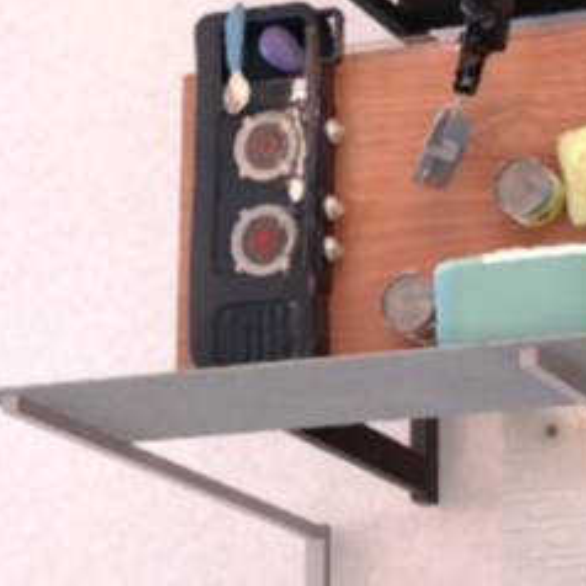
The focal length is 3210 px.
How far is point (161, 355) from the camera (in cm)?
447.7
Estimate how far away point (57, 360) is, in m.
4.538
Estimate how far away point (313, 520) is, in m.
4.324
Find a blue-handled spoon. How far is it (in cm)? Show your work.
Location: (235, 23)
Edge pixels: (236, 3), (236, 110)
Size in pixels = 110 − 3 = 107 px
Real size ≈ 12.8 cm
Distance from the camera = focal length × real size / size in pixels = 3210 × 12.8 / 107 = 384.0 cm
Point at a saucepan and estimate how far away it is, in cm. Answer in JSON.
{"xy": [444, 139], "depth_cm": 348.7}
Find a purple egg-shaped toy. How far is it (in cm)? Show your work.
Location: (284, 43)
Edge pixels: (263, 32), (302, 71)
Size in pixels = √((302 − 263)² + (71 − 32)²) = 55 px
Real size ≈ 6.4 cm
Distance from the camera = focal length × real size / size in pixels = 3210 × 6.4 / 55 = 373.5 cm
